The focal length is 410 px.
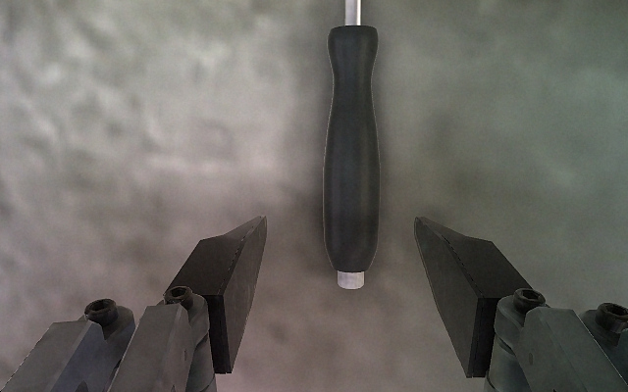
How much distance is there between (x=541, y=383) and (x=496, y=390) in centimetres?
2.1

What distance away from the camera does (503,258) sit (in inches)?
3.81

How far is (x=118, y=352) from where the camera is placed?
0.071 meters

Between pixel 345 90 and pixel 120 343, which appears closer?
pixel 120 343

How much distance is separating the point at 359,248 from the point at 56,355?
0.349 feet

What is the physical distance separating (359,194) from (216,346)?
0.248ft

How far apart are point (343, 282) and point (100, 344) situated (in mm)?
103

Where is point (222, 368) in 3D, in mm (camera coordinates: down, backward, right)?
(38, -89, -20)

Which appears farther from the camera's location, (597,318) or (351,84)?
(351,84)

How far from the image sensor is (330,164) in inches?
5.78

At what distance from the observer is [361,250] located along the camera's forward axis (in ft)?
0.487

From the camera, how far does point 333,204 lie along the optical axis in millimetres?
147

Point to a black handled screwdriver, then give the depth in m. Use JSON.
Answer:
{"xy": [352, 57], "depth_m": 0.139}

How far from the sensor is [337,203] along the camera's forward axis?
0.146m

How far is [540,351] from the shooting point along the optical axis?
0.061 meters

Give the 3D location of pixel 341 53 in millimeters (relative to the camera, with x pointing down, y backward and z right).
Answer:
(-49, -140, 10)

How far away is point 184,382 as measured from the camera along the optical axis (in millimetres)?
65
